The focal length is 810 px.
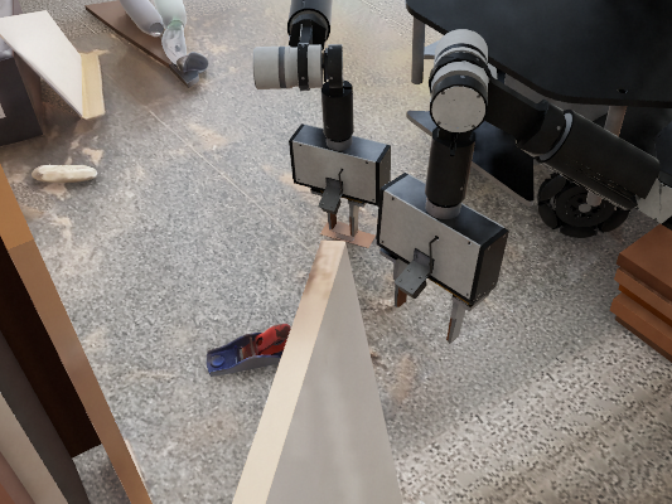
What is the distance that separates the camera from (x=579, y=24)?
43.78 inches

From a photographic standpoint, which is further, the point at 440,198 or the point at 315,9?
the point at 315,9

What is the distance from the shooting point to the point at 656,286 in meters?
1.060

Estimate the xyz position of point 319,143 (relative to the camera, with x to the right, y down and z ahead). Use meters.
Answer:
(-0.024, -0.157, 1.157)

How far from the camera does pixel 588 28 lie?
110.5 cm

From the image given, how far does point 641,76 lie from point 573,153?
28.4 cm

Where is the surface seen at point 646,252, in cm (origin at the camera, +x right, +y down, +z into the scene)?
(41.3, 0.1, 108.3)

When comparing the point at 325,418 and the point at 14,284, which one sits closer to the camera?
the point at 325,418

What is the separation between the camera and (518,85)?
1.269 metres

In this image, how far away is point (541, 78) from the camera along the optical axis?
40.52 inches

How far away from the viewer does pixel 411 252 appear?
2.971 ft

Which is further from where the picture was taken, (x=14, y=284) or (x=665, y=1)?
(x=665, y=1)

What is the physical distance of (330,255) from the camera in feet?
1.893

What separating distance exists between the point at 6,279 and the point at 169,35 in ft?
3.278

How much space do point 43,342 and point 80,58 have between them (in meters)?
0.981

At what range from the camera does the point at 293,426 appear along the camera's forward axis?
1.602 feet

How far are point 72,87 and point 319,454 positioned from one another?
1.219m
